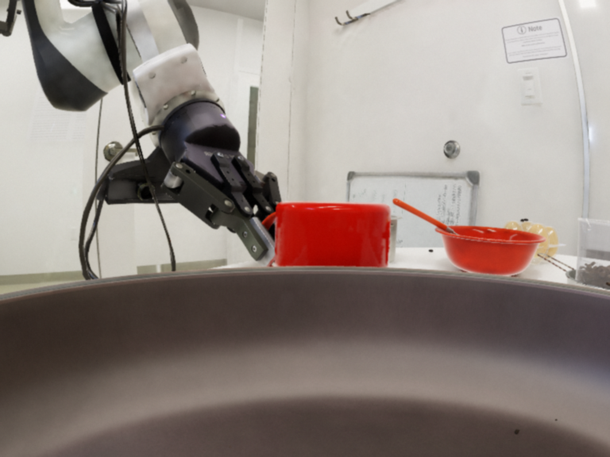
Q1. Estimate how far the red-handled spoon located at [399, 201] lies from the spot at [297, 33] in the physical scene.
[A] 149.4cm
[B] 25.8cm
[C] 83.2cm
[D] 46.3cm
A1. [A]

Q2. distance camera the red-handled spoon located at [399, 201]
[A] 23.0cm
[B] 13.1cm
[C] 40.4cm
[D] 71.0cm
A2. [C]

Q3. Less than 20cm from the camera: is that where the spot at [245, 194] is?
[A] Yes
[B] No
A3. [B]

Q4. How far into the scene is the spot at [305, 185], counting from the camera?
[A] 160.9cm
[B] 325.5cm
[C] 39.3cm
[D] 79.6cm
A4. [A]

